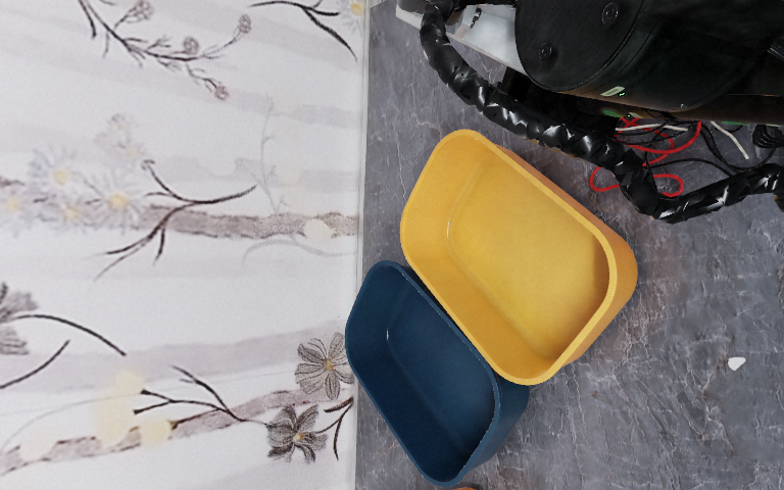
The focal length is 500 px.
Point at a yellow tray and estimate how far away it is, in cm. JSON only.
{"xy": [470, 195], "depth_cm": 57.7}
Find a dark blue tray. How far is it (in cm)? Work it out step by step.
Position in the image: (403, 325)
Opposite edges: (352, 306), (496, 452)
Size in pixels = sqrt((496 - 352)^2 + (452 - 306)^2) = 205 px
Actual size: about 24.5 cm
Depth = focal length * actual size / size in pixels = 500 * 24.5 / 205 = 59.8 cm
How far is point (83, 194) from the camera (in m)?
0.571
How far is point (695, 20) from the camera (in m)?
0.139
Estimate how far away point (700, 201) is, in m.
0.168
